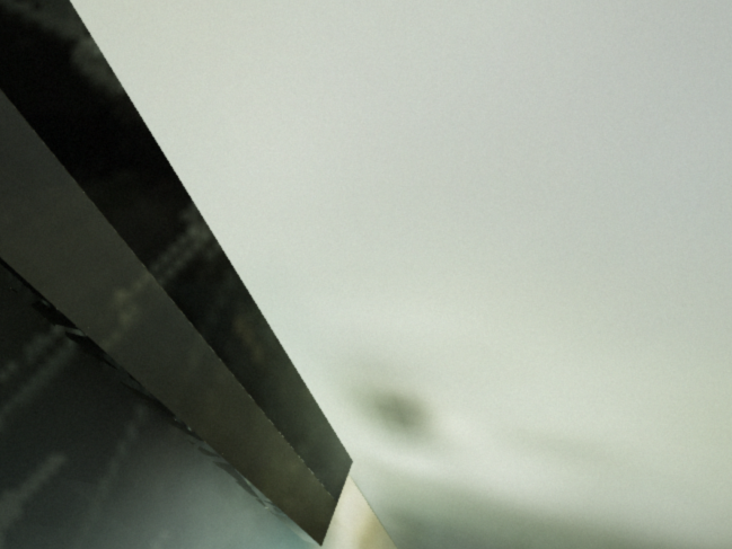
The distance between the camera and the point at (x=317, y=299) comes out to 282 millimetres.
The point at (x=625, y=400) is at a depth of 243 millimetres.
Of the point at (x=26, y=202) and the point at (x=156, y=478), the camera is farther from the point at (x=156, y=478).
